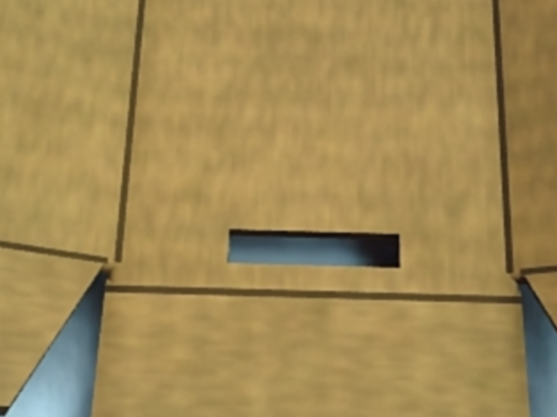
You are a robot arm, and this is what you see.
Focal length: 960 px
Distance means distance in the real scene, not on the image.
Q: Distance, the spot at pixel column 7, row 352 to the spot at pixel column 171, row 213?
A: 2.8cm
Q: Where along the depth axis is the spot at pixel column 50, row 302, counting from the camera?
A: 11.6cm
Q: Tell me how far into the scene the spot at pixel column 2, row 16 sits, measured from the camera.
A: 12.8cm
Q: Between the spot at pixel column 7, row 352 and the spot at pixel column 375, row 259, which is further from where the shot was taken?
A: the spot at pixel column 375, row 259
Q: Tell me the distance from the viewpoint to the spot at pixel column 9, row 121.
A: 12.4cm
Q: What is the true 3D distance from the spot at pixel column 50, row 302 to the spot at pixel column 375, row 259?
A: 4.3cm
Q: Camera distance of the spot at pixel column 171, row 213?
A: 12.6cm
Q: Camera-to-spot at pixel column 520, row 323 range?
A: 12.1cm
